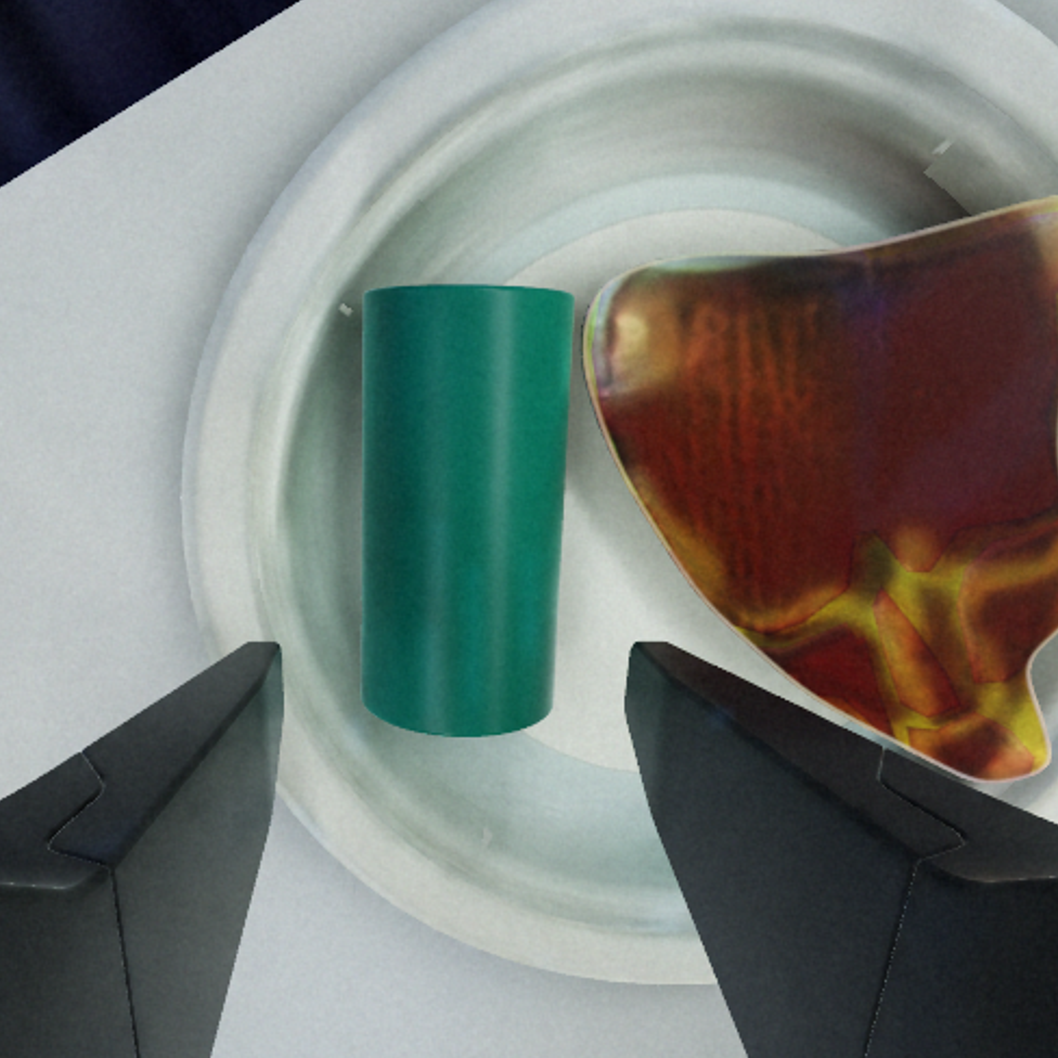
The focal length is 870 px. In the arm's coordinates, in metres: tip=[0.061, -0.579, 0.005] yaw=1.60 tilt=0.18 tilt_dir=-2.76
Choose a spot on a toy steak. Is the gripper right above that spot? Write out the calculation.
Toy steak: at (874, 545)
Where the gripper would land: (454, 663)
Offset right in the picture: about 0.059 m
Offset up in the picture: about 0.014 m
Picture right, in the arm's axes = (cos(yaw), sin(yaw)) = (cos(1.60), sin(1.60)) = (-0.029, 1.000)
Picture up, in the arm's axes = (-sin(yaw), cos(yaw)) = (-1.000, -0.029)
Move = offset right * picture right + offset up * picture up = 0.059 * (-0.029, 1.000) + 0.014 * (-1.000, -0.029) = (-0.016, 0.059) m
New position = tip + move = (0.061, -0.579) + (-0.016, 0.059) = (0.045, -0.520) m
Distance to move = sqrt((-0.016)^2 + 0.059^2) = 0.061 m
Lined up (within 0.02 m)? 0.061 >= 0.02, so no
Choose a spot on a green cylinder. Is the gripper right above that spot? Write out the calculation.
Green cylinder: at (428, 373)
Where the gripper would land: (454, 663)
Offset right in the picture: about -0.004 m
Offset up in the picture: about 0.038 m
Picture right, in the arm's axes = (cos(yaw), sin(yaw)) = (cos(1.60), sin(1.60)) = (-0.029, 1.000)
Picture up, in the arm's axes = (-sin(yaw), cos(yaw)) = (-1.000, -0.029)
Move = offset right * picture right + offset up * picture up = -0.004 * (-0.029, 1.000) + 0.038 * (-1.000, -0.029) = (-0.038, -0.005) m
New position = tip + move = (0.061, -0.579) + (-0.038, -0.005) = (0.023, -0.584) m
Distance to move = sqrt((-0.038)^2 + (-0.005)^2) = 0.038 m
Lined up (within 0.02 m)? 0.038 >= 0.02, so no
